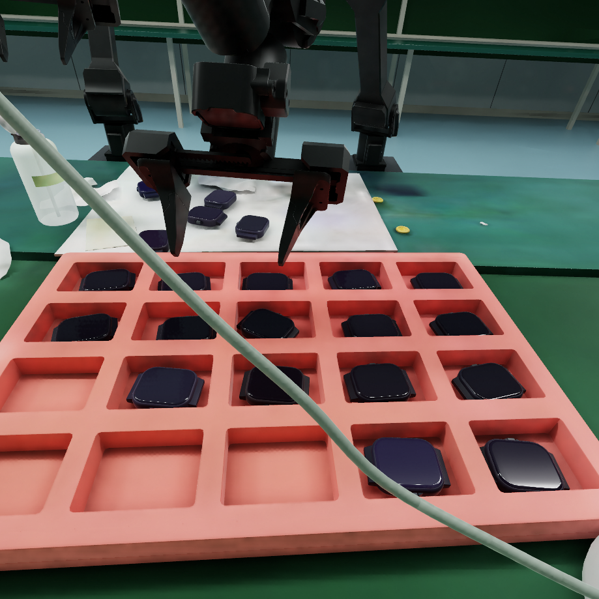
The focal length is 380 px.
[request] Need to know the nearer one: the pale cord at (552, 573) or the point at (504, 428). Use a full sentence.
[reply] Weighing the pale cord at (552, 573) against the point at (504, 428) for camera distance, the nearer is the pale cord at (552, 573).
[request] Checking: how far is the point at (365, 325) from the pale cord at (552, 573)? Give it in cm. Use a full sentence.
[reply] The point at (365, 325) and the pale cord at (552, 573) sit about 26.3cm from each other.
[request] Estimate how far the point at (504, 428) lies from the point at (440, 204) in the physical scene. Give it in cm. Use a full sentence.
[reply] The point at (440, 204) and the point at (504, 428) sit about 47.4cm from each other.
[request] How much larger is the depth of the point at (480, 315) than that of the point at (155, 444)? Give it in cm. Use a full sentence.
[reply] Measured from the camera, the point at (480, 315) sits behind the point at (155, 444) by 14.6cm.
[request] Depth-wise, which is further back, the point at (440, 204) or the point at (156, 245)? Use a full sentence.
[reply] Of the point at (440, 204) and the point at (156, 245), the more distant from the viewpoint is the point at (440, 204).
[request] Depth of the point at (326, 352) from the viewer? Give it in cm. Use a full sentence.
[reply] Seen from the camera, the point at (326, 352) lies at a depth of 36.6cm.
